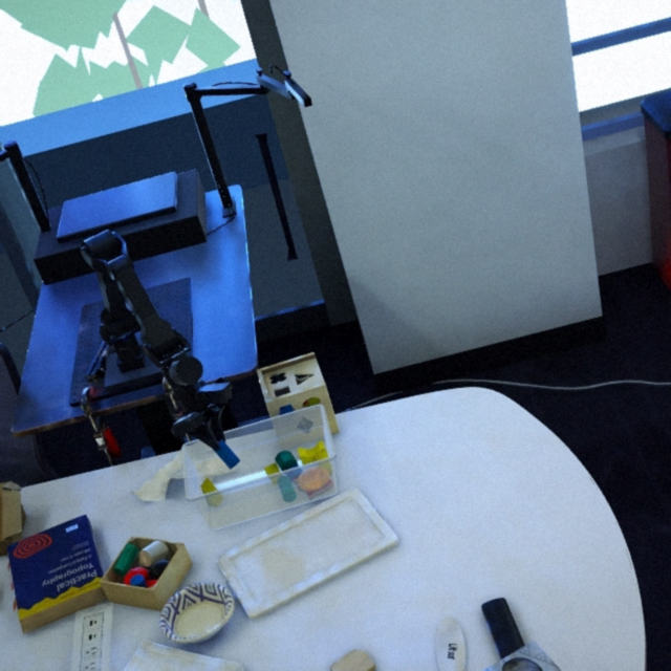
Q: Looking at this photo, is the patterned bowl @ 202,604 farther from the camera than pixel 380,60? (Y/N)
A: N
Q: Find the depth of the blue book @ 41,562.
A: Roughly 2.42 m.
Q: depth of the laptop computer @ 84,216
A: Roughly 3.30 m from the viewpoint.
